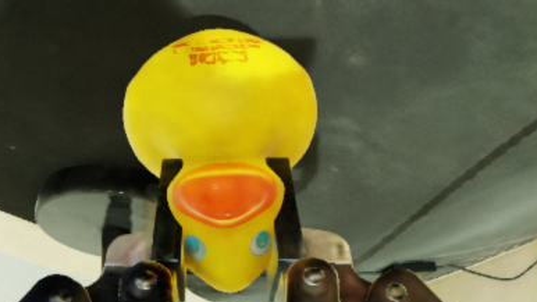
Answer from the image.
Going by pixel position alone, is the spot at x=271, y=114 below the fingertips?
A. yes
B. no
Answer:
B. no
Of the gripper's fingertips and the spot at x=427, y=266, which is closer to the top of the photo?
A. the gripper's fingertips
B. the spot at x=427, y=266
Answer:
A. the gripper's fingertips
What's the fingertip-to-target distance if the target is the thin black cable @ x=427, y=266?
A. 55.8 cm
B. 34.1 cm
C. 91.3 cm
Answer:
B. 34.1 cm
